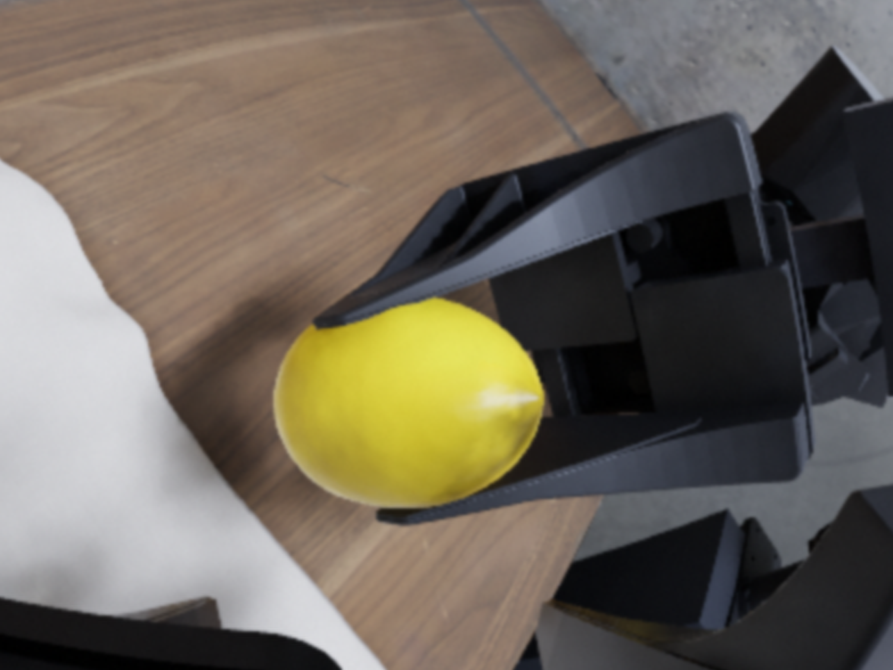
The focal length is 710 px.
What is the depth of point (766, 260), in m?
0.182
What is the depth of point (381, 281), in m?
0.200
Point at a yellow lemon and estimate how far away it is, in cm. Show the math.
Location: (379, 395)
Endpoints: (387, 310), (432, 505)
Apparent size = sqrt((432 - 387)^2 + (505 - 310)^2) = 200 px
Actual size: about 5.0 cm
Distance = focal length * actual size / apparent size = 710 * 5.0 / 200 = 17.8 cm
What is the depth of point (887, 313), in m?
0.178
